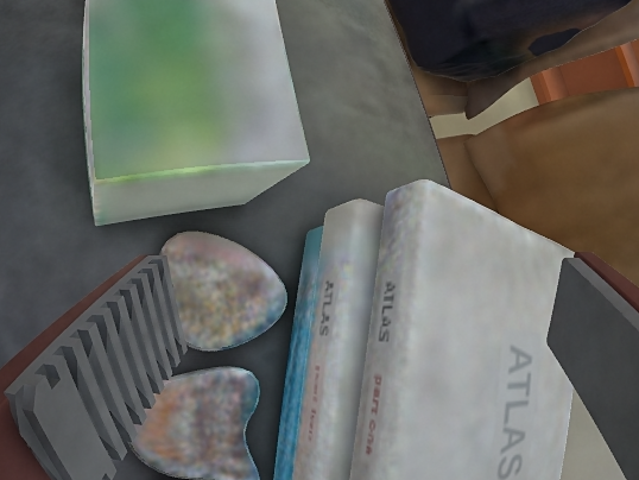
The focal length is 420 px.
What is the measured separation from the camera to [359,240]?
0.182m

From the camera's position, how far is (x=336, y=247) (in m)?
0.189

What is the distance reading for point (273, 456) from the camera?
200 mm

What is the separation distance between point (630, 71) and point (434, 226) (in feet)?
6.216

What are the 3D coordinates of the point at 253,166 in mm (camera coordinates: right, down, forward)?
(-23, -25, 142)

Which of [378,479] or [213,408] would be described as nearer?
[378,479]

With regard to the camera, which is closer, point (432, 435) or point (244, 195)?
point (432, 435)

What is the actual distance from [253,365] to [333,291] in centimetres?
6.0

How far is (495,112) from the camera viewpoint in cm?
160.0

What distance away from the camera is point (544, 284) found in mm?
206

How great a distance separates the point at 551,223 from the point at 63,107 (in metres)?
0.793

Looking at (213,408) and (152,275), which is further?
(213,408)

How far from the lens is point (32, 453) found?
0.037 meters

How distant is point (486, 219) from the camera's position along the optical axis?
0.187 meters

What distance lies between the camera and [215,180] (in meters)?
0.149

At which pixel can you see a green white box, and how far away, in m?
[198, 83], 0.135 m

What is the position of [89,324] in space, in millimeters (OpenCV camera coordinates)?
(-31, 11, 50)

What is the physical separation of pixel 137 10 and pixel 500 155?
2.392 ft
